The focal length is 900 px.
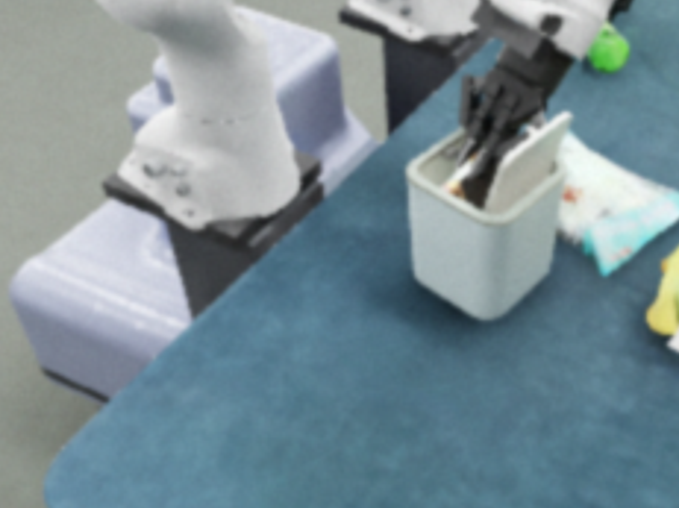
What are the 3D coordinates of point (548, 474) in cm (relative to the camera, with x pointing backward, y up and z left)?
(-89.2, -22.1, -20.6)

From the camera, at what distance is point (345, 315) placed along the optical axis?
1.066 m

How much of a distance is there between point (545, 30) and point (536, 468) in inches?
17.37

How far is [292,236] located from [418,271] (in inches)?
7.06

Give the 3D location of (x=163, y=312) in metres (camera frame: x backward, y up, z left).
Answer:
(-1.552, -0.089, 0.263)

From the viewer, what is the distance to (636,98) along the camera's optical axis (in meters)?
1.324

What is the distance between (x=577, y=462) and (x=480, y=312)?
0.209 meters

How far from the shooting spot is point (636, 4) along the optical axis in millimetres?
1524

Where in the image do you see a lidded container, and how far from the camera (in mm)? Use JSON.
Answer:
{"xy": [492, 280], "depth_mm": 981}

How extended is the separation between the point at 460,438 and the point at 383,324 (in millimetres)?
176

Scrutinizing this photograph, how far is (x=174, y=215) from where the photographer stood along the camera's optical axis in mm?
1177

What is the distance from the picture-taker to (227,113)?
1.071 m

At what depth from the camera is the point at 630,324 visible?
3.323ft

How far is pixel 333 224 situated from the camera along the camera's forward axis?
46.24 inches

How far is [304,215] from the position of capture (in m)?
1.232
